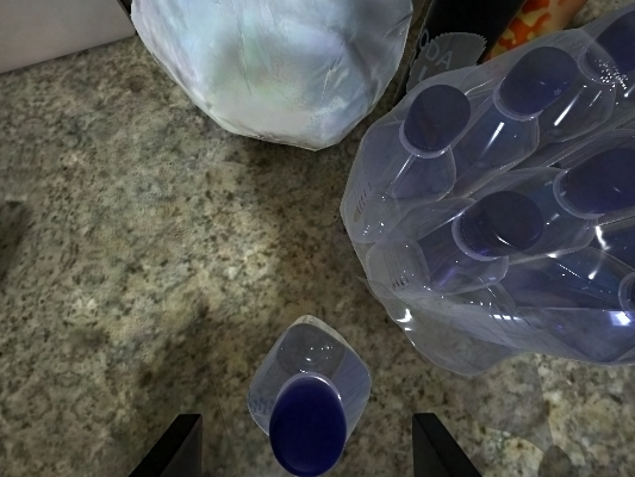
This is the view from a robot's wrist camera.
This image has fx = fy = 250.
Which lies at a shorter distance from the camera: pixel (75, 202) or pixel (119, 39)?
Pixel (75, 202)
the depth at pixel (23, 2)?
Roughly 29.8 cm
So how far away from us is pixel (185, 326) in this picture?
Roughly 27.2 cm
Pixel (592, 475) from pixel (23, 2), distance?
Roughly 79.9 cm
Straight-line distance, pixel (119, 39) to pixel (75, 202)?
Roughly 25.4 cm
